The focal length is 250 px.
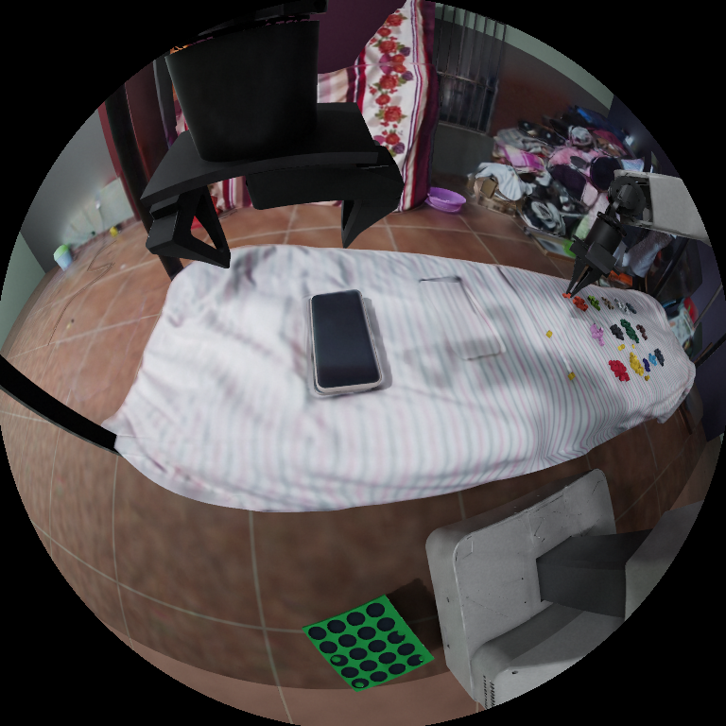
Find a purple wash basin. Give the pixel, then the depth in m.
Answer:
[443,200], 1.486 m

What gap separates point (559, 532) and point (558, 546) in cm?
3.5

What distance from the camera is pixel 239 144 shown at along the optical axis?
0.061 meters

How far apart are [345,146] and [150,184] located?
87mm

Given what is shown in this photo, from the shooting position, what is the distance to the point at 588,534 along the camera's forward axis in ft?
1.103

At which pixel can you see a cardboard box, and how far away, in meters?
(492, 195), 1.604 meters

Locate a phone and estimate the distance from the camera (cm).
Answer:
(335, 360), 29.4 cm

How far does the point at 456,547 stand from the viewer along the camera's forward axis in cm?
36.3

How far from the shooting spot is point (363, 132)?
7.8 centimetres

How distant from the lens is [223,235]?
0.151m

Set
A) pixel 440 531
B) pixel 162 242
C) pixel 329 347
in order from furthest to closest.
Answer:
pixel 440 531 → pixel 329 347 → pixel 162 242

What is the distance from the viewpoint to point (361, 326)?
0.323 m

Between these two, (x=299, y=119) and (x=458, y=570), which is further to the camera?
(x=458, y=570)

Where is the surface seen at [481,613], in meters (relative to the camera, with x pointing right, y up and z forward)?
(0.230, -0.486, 0.278)

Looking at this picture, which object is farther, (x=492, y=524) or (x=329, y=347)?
(x=492, y=524)

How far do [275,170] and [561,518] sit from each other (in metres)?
0.709

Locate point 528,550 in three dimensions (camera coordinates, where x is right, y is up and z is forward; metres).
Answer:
(0.345, -0.390, 0.344)

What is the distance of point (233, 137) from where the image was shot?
0.057 m

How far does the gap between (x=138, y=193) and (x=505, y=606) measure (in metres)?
0.988

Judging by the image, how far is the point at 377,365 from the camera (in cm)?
29.3

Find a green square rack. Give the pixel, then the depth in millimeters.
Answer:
(390, 648), 306 millimeters
